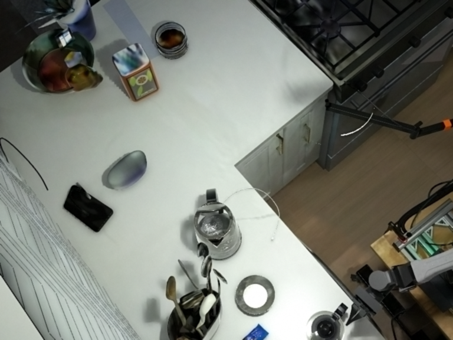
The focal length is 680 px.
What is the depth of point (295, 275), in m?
2.333
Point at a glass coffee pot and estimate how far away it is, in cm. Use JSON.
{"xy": [322, 321], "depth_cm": 217.5}
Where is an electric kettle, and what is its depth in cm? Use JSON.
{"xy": [209, 230], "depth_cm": 232.9}
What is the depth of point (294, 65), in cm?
262.1
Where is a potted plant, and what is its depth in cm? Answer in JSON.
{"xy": [74, 13], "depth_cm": 259.2}
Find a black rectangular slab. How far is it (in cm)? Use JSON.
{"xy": [95, 219], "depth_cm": 244.2}
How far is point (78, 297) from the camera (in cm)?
160.8
